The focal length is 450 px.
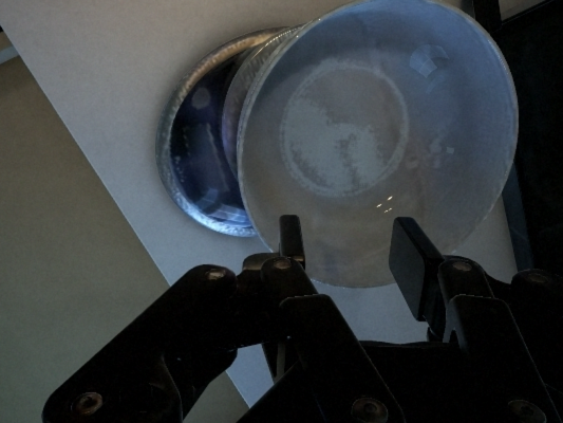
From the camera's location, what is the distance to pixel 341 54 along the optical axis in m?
0.306

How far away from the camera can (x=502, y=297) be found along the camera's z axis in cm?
12.3

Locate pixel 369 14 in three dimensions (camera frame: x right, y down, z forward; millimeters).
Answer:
(54, -121, 278)

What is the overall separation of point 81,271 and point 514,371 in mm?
556

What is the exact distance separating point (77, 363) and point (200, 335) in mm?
567

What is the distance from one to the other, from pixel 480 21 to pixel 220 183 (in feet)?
0.747

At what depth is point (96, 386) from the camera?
0.266 feet

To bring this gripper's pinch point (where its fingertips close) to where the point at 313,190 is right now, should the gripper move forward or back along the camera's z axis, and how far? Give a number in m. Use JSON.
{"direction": "forward", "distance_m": 0.167}

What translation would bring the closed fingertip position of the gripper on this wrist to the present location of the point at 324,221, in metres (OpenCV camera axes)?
(0.009, -0.003, 0.170)

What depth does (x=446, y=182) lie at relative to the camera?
0.335 metres

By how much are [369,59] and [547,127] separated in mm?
184

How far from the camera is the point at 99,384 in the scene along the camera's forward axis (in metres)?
0.082

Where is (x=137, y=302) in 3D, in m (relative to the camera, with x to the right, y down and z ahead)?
(-0.188, 0.119, 0.588)

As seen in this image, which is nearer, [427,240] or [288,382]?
[288,382]

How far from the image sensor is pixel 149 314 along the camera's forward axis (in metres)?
0.102

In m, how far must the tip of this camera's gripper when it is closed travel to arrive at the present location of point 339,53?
0.177

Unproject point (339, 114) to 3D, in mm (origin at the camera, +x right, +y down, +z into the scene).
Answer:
(42, -69, 324)

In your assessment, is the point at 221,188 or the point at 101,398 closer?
the point at 101,398

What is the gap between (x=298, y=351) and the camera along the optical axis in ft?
0.301

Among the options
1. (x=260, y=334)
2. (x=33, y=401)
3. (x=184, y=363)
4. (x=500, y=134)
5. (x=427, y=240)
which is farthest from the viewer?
(x=33, y=401)

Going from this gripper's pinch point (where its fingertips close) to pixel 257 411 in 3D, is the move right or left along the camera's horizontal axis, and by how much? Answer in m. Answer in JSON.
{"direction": "left", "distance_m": 0.028}

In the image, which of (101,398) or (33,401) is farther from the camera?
(33,401)

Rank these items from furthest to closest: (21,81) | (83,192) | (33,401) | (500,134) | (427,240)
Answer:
(33,401)
(83,192)
(21,81)
(500,134)
(427,240)

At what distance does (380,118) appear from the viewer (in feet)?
1.089

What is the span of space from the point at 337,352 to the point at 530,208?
0.396 meters

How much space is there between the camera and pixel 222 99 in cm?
31.5

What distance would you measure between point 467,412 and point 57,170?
0.519 m
